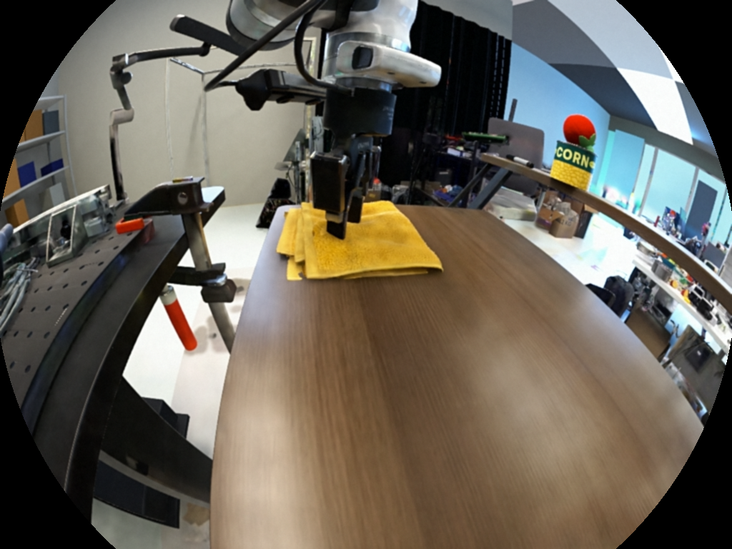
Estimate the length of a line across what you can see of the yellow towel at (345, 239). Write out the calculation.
True span ≈ 17.9 cm
Edges: (278, 242), (420, 237)
Apparent span = √((420 − 278)² + (242 − 237)²) = 142 px
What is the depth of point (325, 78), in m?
0.199
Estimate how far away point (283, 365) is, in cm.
16.4
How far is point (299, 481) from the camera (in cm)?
9.9
